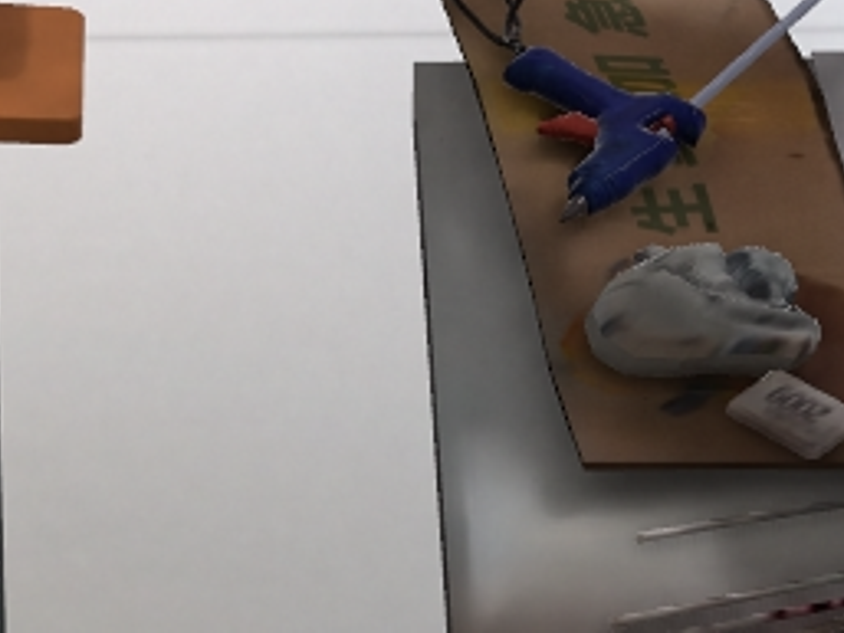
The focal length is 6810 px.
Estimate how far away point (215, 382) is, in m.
4.707
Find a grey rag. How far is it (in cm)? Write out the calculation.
Pixel: (635, 309)
Edges: (591, 309), (800, 309)
Span in pixels = 800 - 591 = 209 px
Real span ~ 10.8 cm
Distance = focal length * real span / span in pixels = 6810 * 10.8 / 209 = 351.9 cm
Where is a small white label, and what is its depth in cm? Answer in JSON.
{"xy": [806, 428], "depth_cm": 341.4}
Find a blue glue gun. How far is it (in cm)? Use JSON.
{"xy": [605, 113], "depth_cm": 359.9}
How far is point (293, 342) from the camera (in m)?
4.748
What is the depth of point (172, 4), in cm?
509.8
